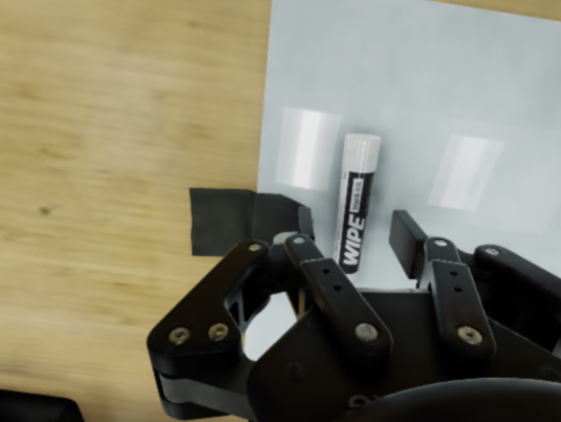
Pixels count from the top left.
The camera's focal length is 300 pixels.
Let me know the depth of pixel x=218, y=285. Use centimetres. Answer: That's 10 cm.
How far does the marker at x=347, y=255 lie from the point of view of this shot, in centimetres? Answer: 17 cm from the camera.
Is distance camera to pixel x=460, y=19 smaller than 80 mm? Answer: no
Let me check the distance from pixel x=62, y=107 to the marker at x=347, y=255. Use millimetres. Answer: approx 179 mm
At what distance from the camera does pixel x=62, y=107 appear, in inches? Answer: Maybe 7 in.
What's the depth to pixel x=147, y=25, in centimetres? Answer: I'd estimate 15 cm.
